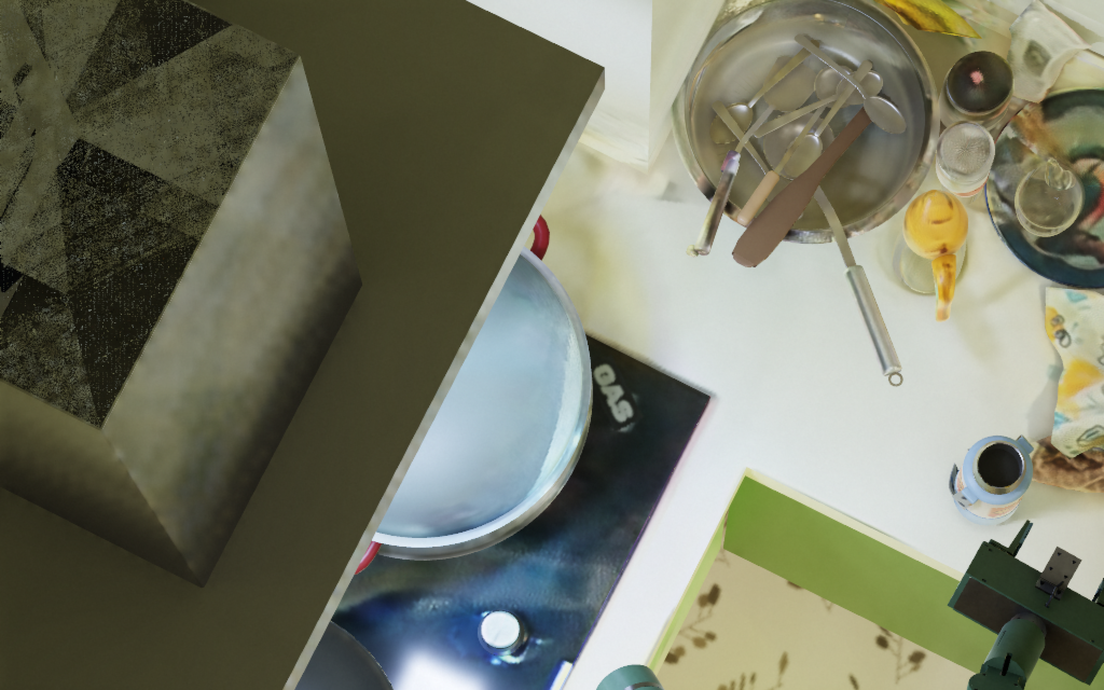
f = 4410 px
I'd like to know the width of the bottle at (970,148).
0.06 meters
